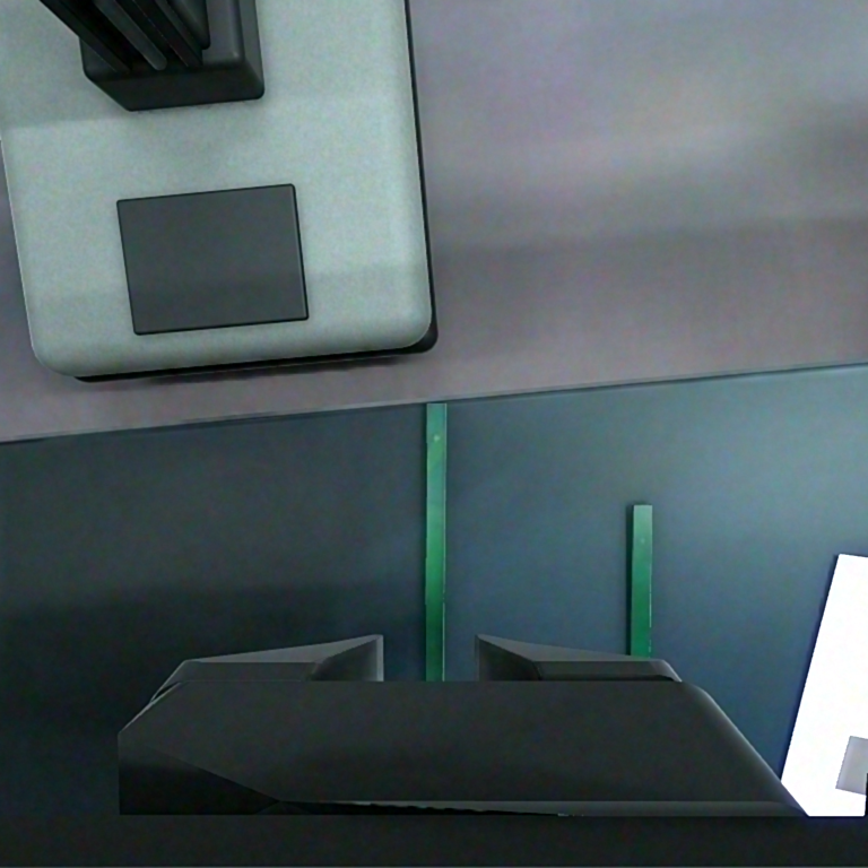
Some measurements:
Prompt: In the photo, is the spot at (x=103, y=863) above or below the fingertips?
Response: Below.

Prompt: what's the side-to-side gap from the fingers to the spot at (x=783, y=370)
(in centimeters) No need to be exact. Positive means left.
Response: -9

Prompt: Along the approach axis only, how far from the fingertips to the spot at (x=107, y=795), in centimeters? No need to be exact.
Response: 2

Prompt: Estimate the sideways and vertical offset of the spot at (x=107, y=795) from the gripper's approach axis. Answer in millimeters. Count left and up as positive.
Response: [93, -50]

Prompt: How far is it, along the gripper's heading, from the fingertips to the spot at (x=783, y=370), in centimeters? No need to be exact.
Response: 2

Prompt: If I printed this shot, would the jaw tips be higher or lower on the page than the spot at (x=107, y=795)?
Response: Higher.

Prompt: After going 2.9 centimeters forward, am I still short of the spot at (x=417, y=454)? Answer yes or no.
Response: No.

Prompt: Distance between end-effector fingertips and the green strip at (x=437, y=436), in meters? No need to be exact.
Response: 0.06

